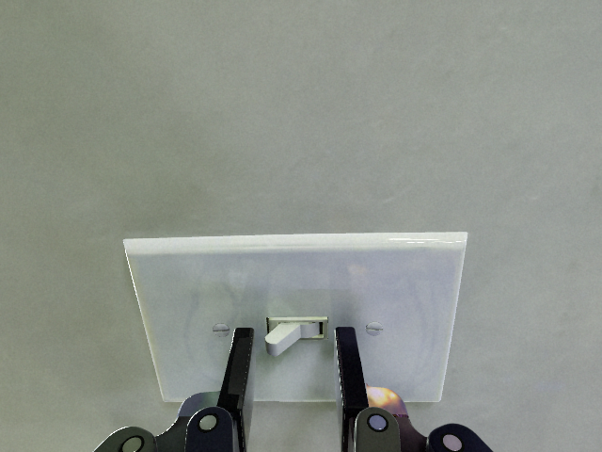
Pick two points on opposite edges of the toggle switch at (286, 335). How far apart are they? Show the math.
Actual size: about 2.1 cm
Endpoints: (265, 346), (312, 322)
Apparent size = sqrt((312 - 265)^2 + (346 - 322)^2) = 53 px
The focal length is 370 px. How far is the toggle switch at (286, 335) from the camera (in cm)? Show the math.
Distance = focal length * actual size / apparent size = 370 * 2.1 / 53 = 14.7 cm
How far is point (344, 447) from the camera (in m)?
0.113
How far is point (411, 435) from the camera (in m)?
0.102
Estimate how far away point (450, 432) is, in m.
0.096
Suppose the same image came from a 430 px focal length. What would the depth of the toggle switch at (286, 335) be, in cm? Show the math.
Distance = focal length * actual size / apparent size = 430 * 2.1 / 53 = 17.0 cm
